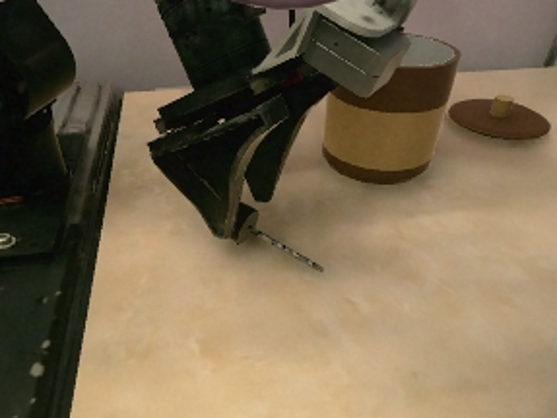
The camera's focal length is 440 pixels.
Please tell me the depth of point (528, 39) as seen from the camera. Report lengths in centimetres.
76.2
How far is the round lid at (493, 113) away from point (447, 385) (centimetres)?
39.9
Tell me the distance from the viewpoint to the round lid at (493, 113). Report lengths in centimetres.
54.9
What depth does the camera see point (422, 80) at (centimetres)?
37.3
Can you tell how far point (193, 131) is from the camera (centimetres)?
26.0
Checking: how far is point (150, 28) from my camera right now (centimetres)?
62.7
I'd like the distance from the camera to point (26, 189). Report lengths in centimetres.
36.0
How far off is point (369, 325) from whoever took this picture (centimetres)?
28.9
